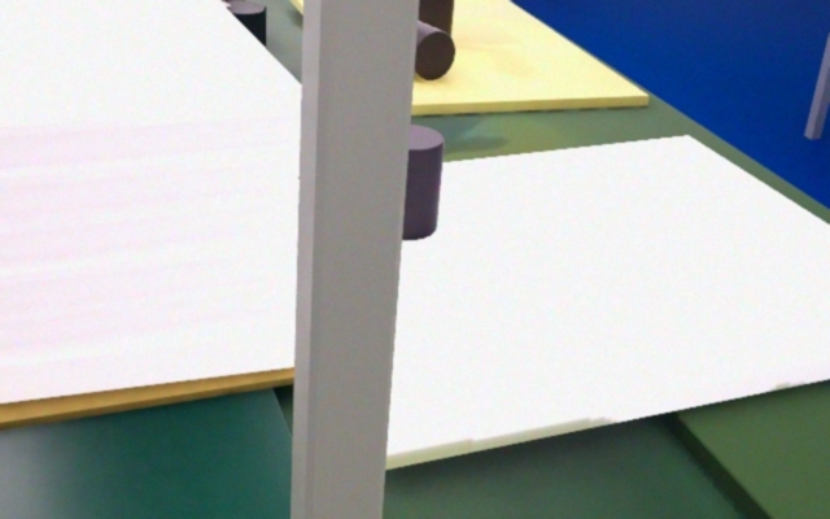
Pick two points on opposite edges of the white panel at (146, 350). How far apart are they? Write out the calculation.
Real size ≈ 4.6 cm
Opposite edges: (144, 328), (151, 385)
Size in pixels = √((151 - 144)² + (385 - 328)²) = 57 px
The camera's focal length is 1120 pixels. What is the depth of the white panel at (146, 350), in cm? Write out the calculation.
Distance = focal length × real size / size in pixels = 1120 × 4.6 / 57 = 90.4 cm
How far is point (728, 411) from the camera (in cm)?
94.3
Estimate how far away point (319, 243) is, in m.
0.427
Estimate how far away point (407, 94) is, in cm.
41.0
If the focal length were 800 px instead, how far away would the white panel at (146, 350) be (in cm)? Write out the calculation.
Distance = focal length × real size / size in pixels = 800 × 4.6 / 57 = 64.6 cm
